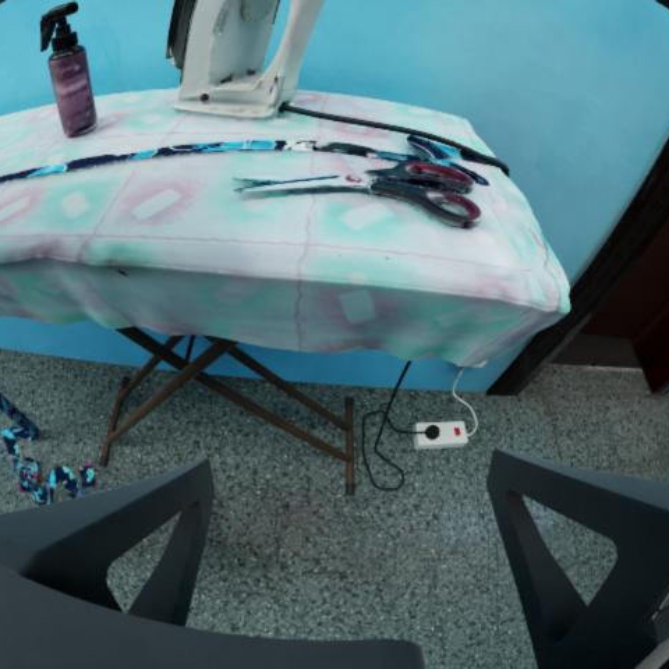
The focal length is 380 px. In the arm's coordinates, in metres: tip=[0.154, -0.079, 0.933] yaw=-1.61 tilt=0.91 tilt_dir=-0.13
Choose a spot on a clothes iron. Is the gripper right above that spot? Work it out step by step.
Clothes iron: pixel (218, 31)
Where the gripper would land: (292, 562)
Offset right in the picture ~ -0.122 m
Offset up in the picture ~ 0.364 m
Picture right, in the arm's axes = (cos(yaw), sin(yaw)) = (cos(-1.61), sin(-1.61)) = (-0.039, -0.999)
Picture up, in the arm's axes = (-sin(yaw), cos(yaw)) = (0.999, -0.039)
Move = offset right * picture right + offset up * picture up = -0.122 * (-0.039, -0.999) + 0.364 * (0.999, -0.039) = (0.368, 0.108) m
New position = tip + move = (0.154, -0.079) + (0.368, 0.108) = (0.522, 0.029) m
Distance to move = sqrt(0.368**2 + 0.108**2) = 0.384 m
Lined up (within 0.02 m)? 0.384 >= 0.02, so no
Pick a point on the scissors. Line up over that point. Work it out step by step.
Scissors: pixel (379, 179)
Where the gripper would land: (292, 562)
Offset right in the picture ~ 0.036 m
Offset up in the picture ~ 0.234 m
Picture right, in the arm's axes = (cos(yaw), sin(yaw)) = (cos(-1.61), sin(-1.61)) = (-0.039, -0.999)
Picture up, in the arm's axes = (-sin(yaw), cos(yaw)) = (0.999, -0.039)
Move = offset right * picture right + offset up * picture up = 0.036 * (-0.039, -0.999) + 0.234 * (0.999, -0.039) = (0.232, -0.045) m
New position = tip + move = (0.154, -0.079) + (0.232, -0.045) = (0.386, -0.124) m
Distance to move = sqrt(0.232**2 + (-0.045)**2) = 0.236 m
Already lined up (within 0.02 m)? 0.236 >= 0.02, so no
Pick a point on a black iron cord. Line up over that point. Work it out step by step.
Black iron cord: pixel (495, 162)
Where the gripper would land: (292, 562)
Offset right in the picture ~ 0.173 m
Offset up in the picture ~ 0.320 m
Picture right, in the arm's axes = (cos(yaw), sin(yaw)) = (cos(-1.61), sin(-1.61)) = (-0.039, -0.999)
Picture up, in the arm's axes = (-sin(yaw), cos(yaw)) = (0.999, -0.039)
Move = offset right * picture right + offset up * picture up = 0.173 * (-0.039, -0.999) + 0.320 * (0.999, -0.039) = (0.313, -0.185) m
New position = tip + move = (0.154, -0.079) + (0.313, -0.185) = (0.467, -0.264) m
Distance to move = sqrt(0.313**2 + (-0.185)**2) = 0.364 m
Already lined up (within 0.02 m)? 0.364 >= 0.02, so no
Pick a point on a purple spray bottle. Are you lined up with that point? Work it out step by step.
Purple spray bottle: pixel (71, 68)
Where the gripper would land: (292, 562)
Offset right in the picture ~ -0.275 m
Offset up in the picture ~ 0.335 m
Picture right, in the arm's axes = (cos(yaw), sin(yaw)) = (cos(-1.61), sin(-1.61)) = (-0.039, -0.999)
Picture up, in the arm's axes = (-sin(yaw), cos(yaw)) = (0.999, -0.039)
Move = offset right * picture right + offset up * picture up = -0.275 * (-0.039, -0.999) + 0.335 * (0.999, -0.039) = (0.345, 0.262) m
New position = tip + move = (0.154, -0.079) + (0.345, 0.262) = (0.499, 0.183) m
Distance to move = sqrt(0.345**2 + 0.262**2) = 0.433 m
Lined up (within 0.02 m)? 0.433 >= 0.02, so no
